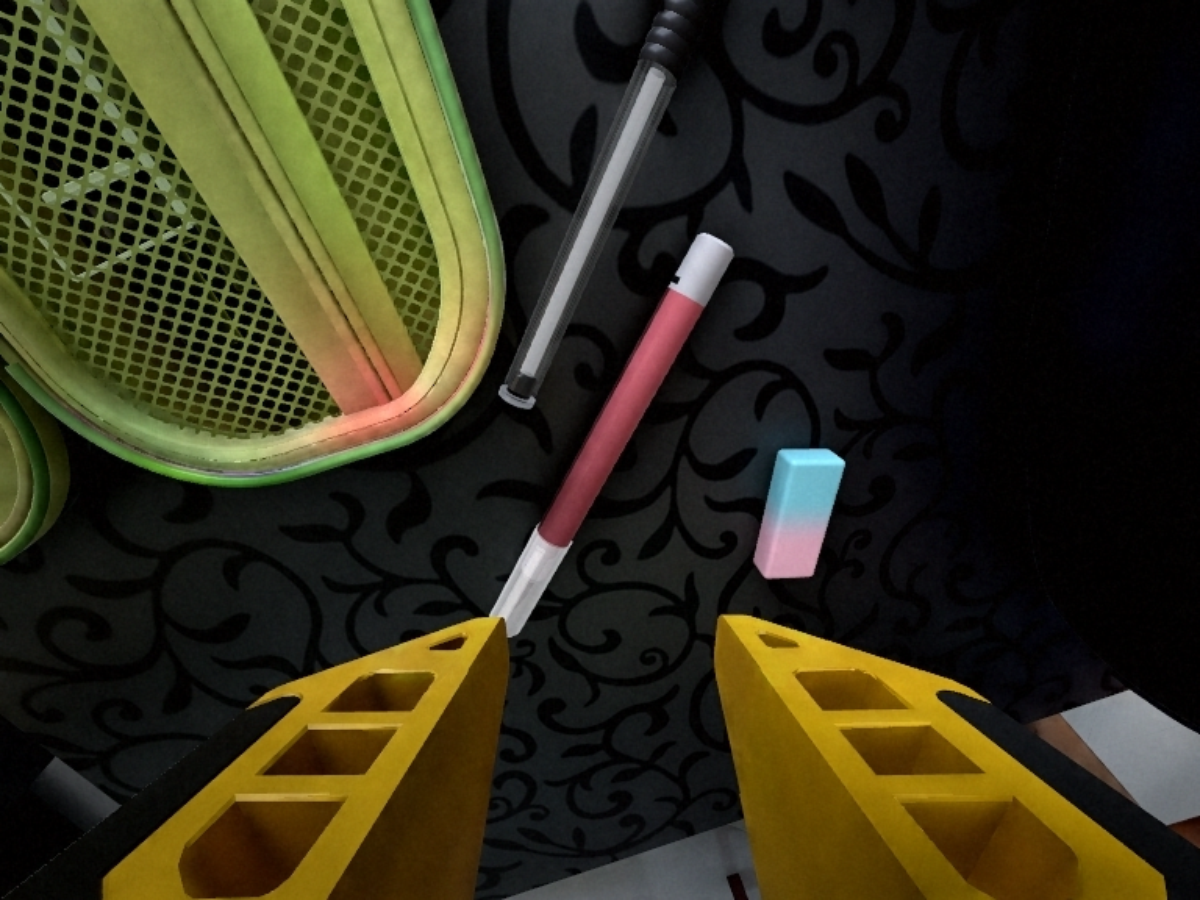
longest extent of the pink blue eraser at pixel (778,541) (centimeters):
5
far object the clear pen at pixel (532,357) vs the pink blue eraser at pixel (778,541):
pink blue eraser
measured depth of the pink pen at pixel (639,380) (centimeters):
14
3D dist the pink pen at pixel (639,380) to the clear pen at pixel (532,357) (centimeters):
3
